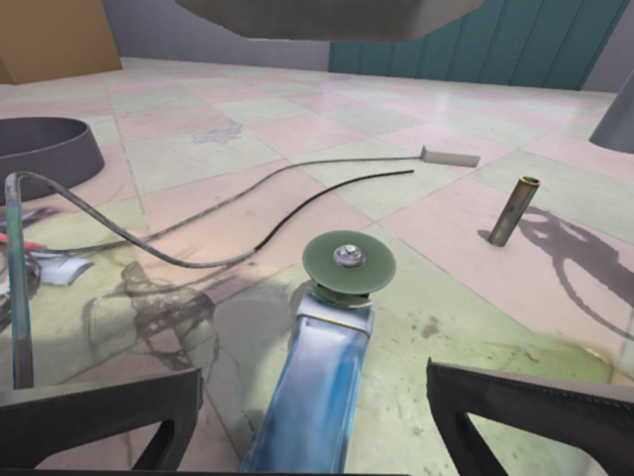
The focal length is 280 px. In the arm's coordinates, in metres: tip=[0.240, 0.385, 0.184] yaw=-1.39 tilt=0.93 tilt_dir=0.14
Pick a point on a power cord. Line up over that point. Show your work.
Power cord: pixel (25, 373)
Going straight down, the gripper lands at: (308, 464)
Gap right in the image ≈ -0.119 m
Gap up in the image ≈ 0.013 m
Image right, in the arm's axes = (cos(yaw), sin(yaw)) = (cos(-1.39), sin(-1.39)) = (0.180, -0.984)
Image up, in the arm's axes = (-sin(yaw), cos(yaw)) = (0.984, 0.180)
Move = gap right × image right + gap up × image up = -0.119 × (0.180, -0.984) + 0.013 × (0.984, 0.180) = (-0.009, 0.119) m
New position = tip + move = (0.240, 0.385) + (-0.009, 0.119) = (0.231, 0.504) m
Distance to move = √((-0.009)² + 0.119²) = 0.119 m
Lined up to begin with (within 0.02 m)? 0.119 ≥ 0.02, so no
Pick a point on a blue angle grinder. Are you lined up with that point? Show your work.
Blue angle grinder: pixel (356, 262)
Going straight down, the gripper lands at: (308, 464)
Gap right in the image ≈ 0.037 m
Gap up in the image ≈ 0.128 m
Image right, in the arm's axes = (cos(yaw), sin(yaw)) = (cos(-1.39), sin(-1.39)) = (0.180, -0.984)
Image up, in the arm's axes = (-sin(yaw), cos(yaw)) = (0.984, 0.180)
Move = gap right × image right + gap up × image up = 0.037 × (0.180, -0.984) + 0.128 × (0.984, 0.180) = (0.133, -0.013) m
New position = tip + move = (0.240, 0.385) + (0.133, -0.013) = (0.373, 0.372) m
Distance to move = √(0.133² + (-0.013)²) = 0.134 m
Lined up (within 0.02 m)? 0.134 ≥ 0.02, so no
